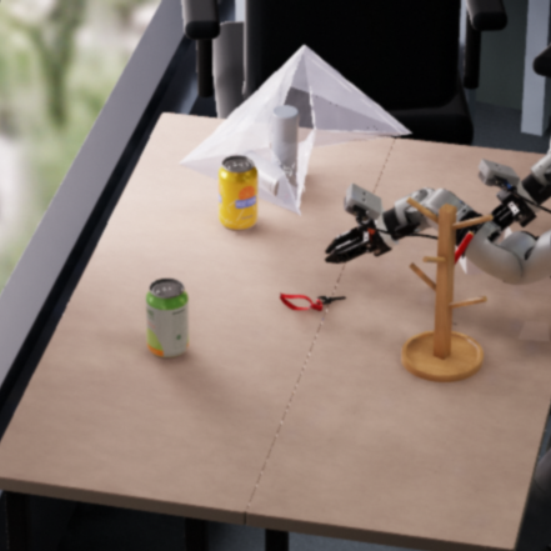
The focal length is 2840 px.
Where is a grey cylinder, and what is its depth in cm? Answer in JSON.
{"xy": [284, 133], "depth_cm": 480.2}
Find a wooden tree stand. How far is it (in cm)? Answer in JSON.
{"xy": [439, 352], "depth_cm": 436.1}
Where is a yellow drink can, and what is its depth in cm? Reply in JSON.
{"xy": [239, 204], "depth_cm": 467.1}
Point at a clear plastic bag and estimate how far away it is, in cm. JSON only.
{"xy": [329, 115], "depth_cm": 490.2}
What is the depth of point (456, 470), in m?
4.137
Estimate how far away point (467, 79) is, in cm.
574.7
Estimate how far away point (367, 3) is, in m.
5.313
